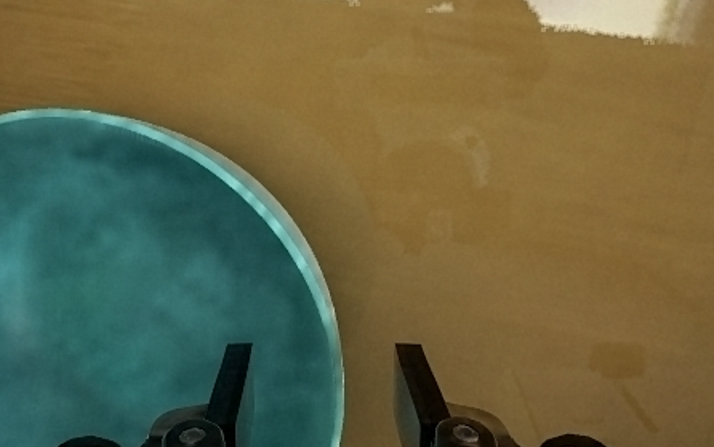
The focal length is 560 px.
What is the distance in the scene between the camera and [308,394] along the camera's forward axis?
220mm

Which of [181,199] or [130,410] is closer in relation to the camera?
[181,199]

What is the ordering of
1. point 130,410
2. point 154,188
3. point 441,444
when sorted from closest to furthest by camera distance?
point 441,444 → point 154,188 → point 130,410

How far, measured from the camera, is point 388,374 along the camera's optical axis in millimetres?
243

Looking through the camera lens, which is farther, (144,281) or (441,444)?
(144,281)

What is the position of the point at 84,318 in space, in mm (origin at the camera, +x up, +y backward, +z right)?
(-43, -247, -123)

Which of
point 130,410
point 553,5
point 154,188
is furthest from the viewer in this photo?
point 130,410

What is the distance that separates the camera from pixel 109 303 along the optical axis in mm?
245

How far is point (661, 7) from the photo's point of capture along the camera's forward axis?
7.84 inches

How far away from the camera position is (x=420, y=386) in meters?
0.14

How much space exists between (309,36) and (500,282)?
0.12 meters

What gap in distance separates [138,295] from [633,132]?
0.681ft

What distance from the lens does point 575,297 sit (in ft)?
0.74

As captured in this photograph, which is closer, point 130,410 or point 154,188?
point 154,188

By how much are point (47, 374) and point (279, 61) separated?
171 mm

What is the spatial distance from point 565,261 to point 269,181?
0.391 ft

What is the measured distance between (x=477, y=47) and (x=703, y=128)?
0.08m

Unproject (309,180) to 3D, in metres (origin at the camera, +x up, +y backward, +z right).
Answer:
(0.018, -0.226, -0.019)

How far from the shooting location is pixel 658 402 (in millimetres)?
234

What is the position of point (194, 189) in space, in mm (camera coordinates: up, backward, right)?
(14, -223, -66)

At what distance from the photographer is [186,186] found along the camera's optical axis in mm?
223

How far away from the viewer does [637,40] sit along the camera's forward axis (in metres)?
0.20
